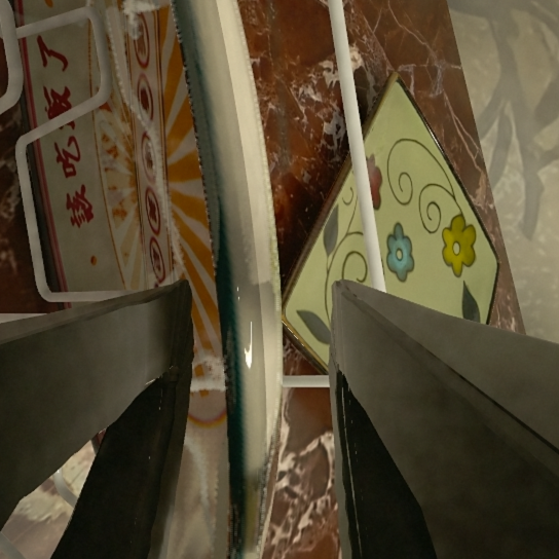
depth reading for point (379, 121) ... 38.9cm
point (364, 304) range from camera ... 5.8cm
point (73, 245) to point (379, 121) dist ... 23.3cm
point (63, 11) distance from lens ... 18.7cm
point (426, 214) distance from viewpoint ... 44.6cm
